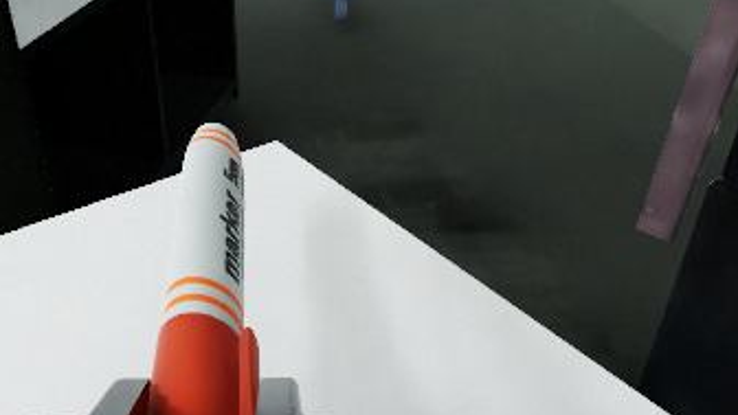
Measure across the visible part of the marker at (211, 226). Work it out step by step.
True span ~ 1.7 cm
Edges: (175, 222), (243, 231)
Span in the image = sqrt((243 - 175)**2 + (231 - 222)**2) = 69 px
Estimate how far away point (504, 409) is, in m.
0.183
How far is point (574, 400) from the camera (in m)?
0.184
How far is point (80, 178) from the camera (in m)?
1.364
